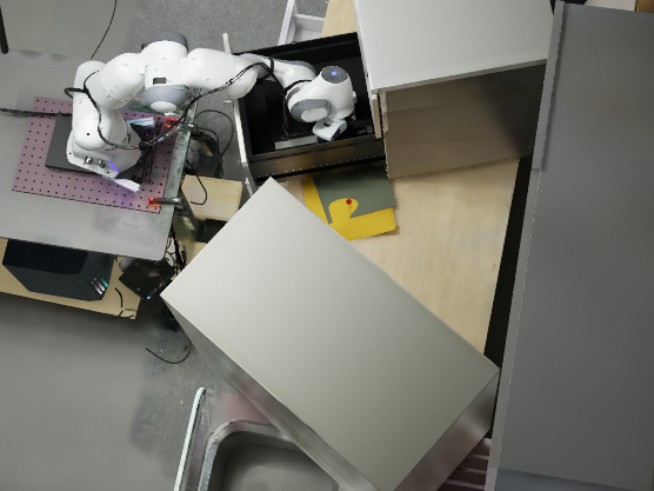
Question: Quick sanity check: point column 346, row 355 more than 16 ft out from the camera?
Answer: No.

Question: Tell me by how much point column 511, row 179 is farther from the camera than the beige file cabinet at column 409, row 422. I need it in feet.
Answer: 3.1 ft.

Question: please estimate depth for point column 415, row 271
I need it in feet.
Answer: 13.8 ft.

